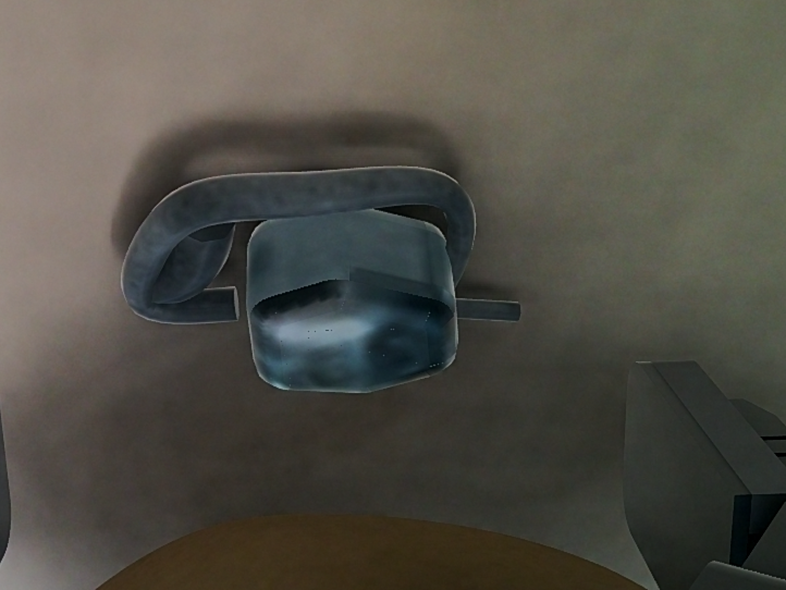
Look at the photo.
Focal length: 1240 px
Query: Along the approach direction, how far must the gripper still advance to reach the dark gadget? I need it in inches.
Result: 1.6
Query: Measure how far the surface at column 97, row 412 is from the gripper's fingertips. I need it in inches.
Result: 4.0
Query: By how much, and which way, is the dark gadget off to the side of the gripper? I need it in inches. Positive means right.
Result: 0.3
Query: what's the forward distance to the surface at column 83, row 289 from the fingertips along the approach axis
I need it in inches.
Result: 2.7
